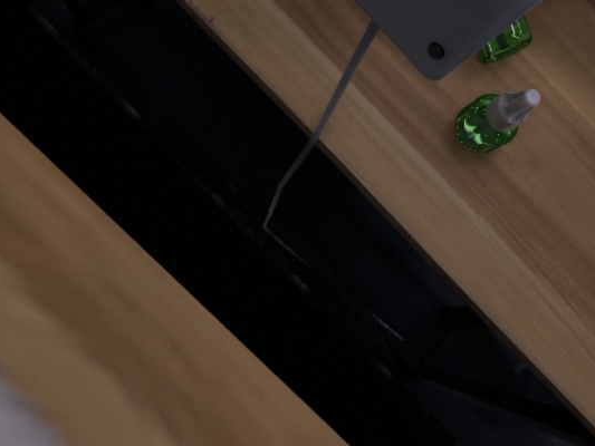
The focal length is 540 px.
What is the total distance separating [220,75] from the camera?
3.772ft

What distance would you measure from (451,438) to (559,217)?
737 millimetres

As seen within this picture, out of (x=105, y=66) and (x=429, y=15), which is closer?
(x=429, y=15)

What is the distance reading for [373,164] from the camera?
0.455 m

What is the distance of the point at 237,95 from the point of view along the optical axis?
115.1cm

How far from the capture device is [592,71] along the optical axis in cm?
50.5

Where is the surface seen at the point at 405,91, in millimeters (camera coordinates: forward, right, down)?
(469, 94, -114)

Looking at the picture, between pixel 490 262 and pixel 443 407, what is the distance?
0.784 metres

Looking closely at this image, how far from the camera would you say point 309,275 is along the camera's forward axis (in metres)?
1.129

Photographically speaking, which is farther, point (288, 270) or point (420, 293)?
point (420, 293)

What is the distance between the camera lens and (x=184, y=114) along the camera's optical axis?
112.5cm

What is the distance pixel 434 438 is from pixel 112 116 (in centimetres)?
95.3

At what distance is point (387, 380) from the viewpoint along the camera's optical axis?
3.707 ft

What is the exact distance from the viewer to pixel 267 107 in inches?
45.64

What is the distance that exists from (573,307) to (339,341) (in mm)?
691

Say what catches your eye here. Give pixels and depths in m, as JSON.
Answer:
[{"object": "green liquid bottle", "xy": [467, 133], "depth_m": 0.453}, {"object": "power strip cable", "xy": [337, 96], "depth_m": 0.366}]

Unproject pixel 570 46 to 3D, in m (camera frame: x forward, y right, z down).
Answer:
(0.505, 0.254, -0.165)

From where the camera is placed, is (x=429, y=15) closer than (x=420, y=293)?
Yes
